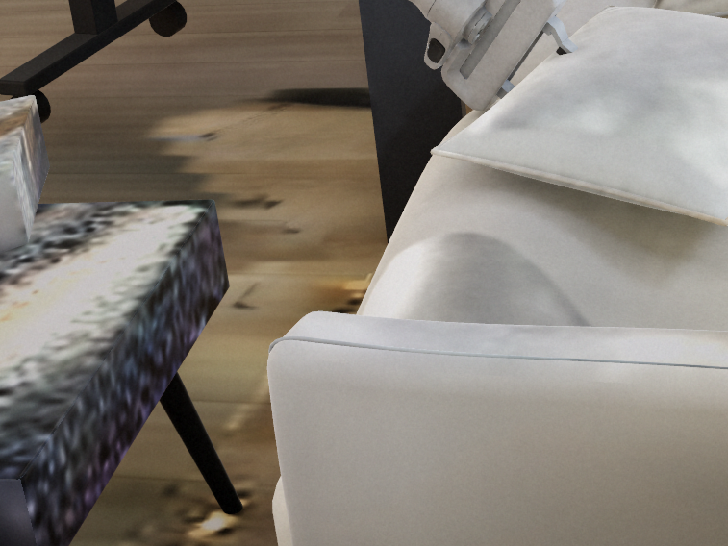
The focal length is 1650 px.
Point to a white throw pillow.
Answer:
(658,139)

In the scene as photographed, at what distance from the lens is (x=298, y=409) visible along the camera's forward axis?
4.281 feet

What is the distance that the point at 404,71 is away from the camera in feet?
8.374

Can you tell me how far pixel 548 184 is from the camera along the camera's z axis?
5.972 feet

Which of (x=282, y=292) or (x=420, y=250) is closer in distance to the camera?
(x=420, y=250)

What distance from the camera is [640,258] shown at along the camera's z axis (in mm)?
1745

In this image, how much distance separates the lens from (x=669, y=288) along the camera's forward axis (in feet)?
5.560

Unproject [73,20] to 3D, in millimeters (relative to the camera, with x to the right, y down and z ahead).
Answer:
(-600, -522, 3401)

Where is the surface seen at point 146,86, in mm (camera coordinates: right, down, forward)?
(-460, -394, 3484)

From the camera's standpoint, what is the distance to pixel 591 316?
161.4cm

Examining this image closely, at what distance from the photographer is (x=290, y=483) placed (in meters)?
1.341

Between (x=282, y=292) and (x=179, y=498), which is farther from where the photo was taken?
(x=282, y=292)

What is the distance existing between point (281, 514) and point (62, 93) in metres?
2.206

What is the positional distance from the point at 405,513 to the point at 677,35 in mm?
881

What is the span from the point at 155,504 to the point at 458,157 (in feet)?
2.125

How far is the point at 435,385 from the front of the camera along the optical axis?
1.252 metres

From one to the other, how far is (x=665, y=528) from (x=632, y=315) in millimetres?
434

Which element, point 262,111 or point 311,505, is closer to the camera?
point 311,505
